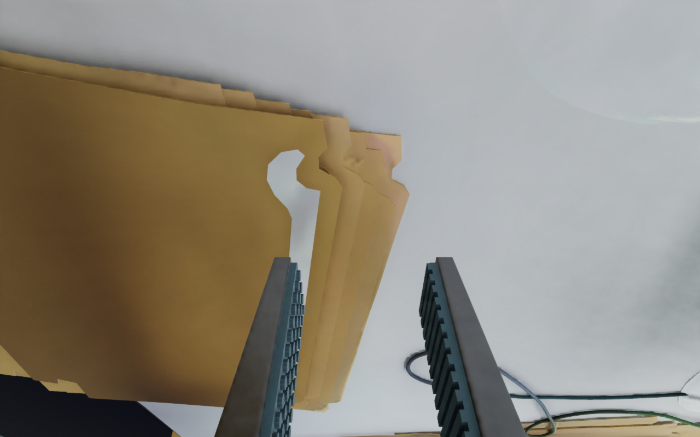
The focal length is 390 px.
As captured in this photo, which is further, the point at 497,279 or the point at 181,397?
the point at 181,397

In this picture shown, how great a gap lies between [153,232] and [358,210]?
0.10m

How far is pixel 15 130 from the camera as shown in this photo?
153 millimetres

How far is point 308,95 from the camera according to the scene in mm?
148

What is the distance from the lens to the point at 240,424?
77 millimetres

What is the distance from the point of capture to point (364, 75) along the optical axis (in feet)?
0.47

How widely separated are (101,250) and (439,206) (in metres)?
0.17

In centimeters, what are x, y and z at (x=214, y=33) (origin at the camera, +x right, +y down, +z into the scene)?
(-4.7, -6.4, 13.4)

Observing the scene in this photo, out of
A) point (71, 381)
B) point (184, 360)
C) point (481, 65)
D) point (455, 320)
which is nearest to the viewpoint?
point (455, 320)

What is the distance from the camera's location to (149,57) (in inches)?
5.52

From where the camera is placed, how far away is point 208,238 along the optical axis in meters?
0.19

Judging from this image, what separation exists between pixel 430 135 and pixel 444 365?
96 millimetres

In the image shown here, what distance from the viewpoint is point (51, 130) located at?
0.502 feet

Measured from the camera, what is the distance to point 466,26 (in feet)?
0.43

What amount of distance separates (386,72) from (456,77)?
0.03 metres

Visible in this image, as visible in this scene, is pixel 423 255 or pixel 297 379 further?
pixel 297 379

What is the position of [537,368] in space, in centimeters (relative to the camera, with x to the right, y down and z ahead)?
(14.2, 11.4, 29.4)
